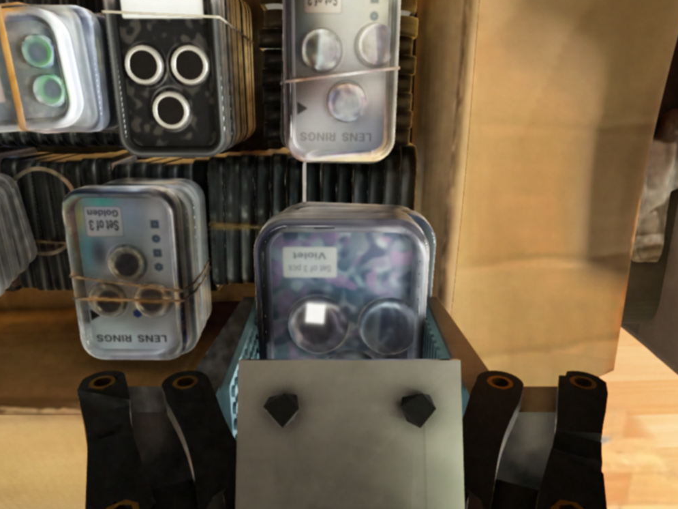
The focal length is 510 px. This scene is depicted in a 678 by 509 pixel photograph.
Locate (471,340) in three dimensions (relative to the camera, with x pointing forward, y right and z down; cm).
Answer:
(24.4, 6.4, 4.1)

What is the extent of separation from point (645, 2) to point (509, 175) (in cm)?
9.0

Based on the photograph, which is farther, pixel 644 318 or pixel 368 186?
pixel 644 318

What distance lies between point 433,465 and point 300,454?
0.016 metres

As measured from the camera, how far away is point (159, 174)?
0.971 feet

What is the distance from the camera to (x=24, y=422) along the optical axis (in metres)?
0.257

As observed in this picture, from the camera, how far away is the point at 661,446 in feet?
3.022

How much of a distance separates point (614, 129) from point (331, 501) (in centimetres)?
23.9

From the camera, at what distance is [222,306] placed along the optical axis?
0.363 metres

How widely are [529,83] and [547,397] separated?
0.145 m

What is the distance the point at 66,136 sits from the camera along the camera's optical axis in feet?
0.939

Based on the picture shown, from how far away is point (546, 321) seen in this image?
10.17 inches

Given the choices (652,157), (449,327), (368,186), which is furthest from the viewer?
(652,157)

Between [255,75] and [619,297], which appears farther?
[255,75]

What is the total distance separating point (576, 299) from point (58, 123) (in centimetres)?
26.3

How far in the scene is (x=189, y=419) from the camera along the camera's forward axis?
0.110m

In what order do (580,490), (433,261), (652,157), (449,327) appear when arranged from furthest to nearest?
(652,157), (433,261), (449,327), (580,490)

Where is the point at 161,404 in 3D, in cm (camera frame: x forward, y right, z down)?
(12.3, -4.3, 3.6)

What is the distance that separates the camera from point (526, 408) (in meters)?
0.122

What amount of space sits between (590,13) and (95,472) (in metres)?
0.238

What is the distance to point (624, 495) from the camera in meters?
0.953

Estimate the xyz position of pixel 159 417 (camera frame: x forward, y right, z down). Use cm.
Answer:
(12.1, -4.2, 3.9)

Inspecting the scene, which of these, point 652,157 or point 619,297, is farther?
point 652,157
